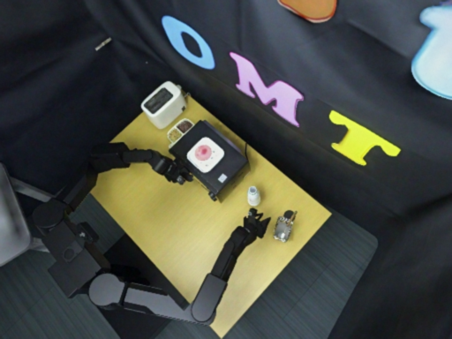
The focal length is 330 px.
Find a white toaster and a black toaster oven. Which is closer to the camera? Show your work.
White toaster: pixel (161, 108), depth ≈ 177.9 cm
Black toaster oven: pixel (229, 163), depth ≈ 159.1 cm
Compare the depths: 159.1 < 177.9
Closer: black toaster oven
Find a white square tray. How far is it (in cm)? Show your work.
Location: (216, 156)
Endpoints: (195, 165), (216, 144)
Size in pixels = √((216 - 195)² + (165 - 144)²) = 30 px
Real size ≈ 14.5 cm
Depth = focal length · real size / size in pixels = 330 · 14.5 / 30 = 159.5 cm
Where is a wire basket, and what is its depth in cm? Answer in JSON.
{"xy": [282, 229], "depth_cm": 164.7}
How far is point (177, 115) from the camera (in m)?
1.91
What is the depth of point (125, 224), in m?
1.75
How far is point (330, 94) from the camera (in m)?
1.13
